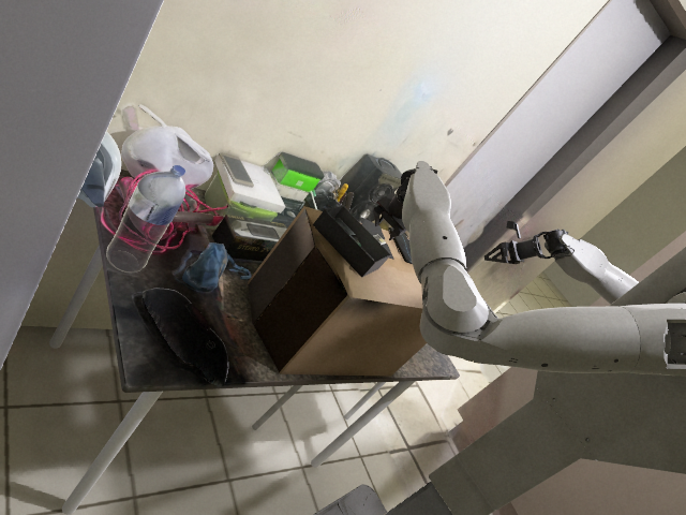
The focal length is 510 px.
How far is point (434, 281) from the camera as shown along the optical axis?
36.16 inches

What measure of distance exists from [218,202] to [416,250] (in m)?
0.764

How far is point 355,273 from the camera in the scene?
4.007 feet

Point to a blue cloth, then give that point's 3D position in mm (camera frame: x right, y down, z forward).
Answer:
(202, 269), at (-364, 32, 1311)

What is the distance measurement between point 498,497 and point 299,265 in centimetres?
75.1

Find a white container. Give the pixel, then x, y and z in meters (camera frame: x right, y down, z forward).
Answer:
(172,148), at (-0.460, -0.293, 1.364)

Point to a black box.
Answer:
(369,245)

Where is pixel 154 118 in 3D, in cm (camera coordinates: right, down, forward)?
(-50.2, -37.0, 135.3)

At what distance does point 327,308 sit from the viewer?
1174 mm

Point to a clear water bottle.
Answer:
[136,237]

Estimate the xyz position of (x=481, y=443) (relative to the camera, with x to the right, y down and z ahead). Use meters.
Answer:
(0.348, 0.467, 1.272)

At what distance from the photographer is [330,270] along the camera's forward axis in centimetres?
116.9

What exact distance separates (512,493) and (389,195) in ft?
2.602

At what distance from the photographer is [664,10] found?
2008mm

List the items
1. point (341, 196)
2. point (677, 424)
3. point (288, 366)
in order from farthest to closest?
1. point (341, 196)
2. point (288, 366)
3. point (677, 424)

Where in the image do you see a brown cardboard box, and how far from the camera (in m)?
(324, 300), 1.181 m

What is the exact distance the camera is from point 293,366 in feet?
4.161

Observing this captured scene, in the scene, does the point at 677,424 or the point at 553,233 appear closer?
the point at 677,424

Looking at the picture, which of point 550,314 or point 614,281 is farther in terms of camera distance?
point 614,281

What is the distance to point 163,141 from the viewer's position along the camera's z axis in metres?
1.352

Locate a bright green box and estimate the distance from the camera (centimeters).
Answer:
[293,178], 168.6 centimeters

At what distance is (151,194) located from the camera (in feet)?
3.549

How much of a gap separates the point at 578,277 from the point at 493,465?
68.5 cm
